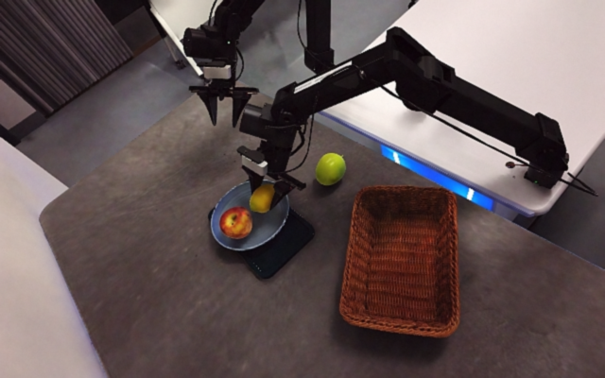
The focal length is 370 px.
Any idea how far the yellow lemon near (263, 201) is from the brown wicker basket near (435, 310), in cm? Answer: 41.2
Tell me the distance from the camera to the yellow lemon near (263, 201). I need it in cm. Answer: 82.4
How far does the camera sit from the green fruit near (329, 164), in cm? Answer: 84.2
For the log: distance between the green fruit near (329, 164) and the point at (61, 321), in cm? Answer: 67.9
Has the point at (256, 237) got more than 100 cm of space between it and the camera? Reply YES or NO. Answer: NO.
